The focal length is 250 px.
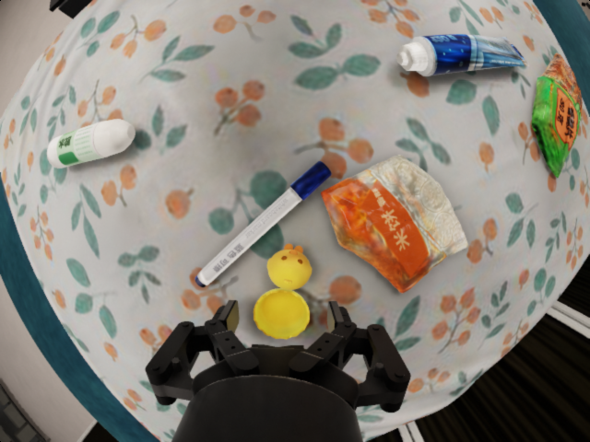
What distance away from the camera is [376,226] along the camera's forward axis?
190mm

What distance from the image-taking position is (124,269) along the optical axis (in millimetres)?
216

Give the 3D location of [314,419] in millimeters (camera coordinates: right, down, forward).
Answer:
(6, 61, 61)

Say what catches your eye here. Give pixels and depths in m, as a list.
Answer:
- yellow scalloped bowl (284, 314): 0.219 m

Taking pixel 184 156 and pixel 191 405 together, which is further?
pixel 184 156

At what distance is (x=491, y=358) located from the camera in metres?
0.234

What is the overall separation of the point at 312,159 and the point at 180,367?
0.177m

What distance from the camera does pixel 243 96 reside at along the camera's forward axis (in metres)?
0.196

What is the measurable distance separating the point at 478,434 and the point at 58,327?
846mm

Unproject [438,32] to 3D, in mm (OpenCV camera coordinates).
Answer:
(151, -199, 184)

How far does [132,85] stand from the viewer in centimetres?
19.3

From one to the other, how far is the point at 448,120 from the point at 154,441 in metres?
0.602

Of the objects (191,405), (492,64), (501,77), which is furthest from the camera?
(501,77)

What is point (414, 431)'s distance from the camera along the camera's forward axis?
0.446 metres

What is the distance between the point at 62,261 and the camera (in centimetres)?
21.7

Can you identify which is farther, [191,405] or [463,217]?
[463,217]

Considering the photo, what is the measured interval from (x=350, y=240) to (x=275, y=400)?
0.477ft

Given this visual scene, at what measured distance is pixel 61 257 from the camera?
0.708ft
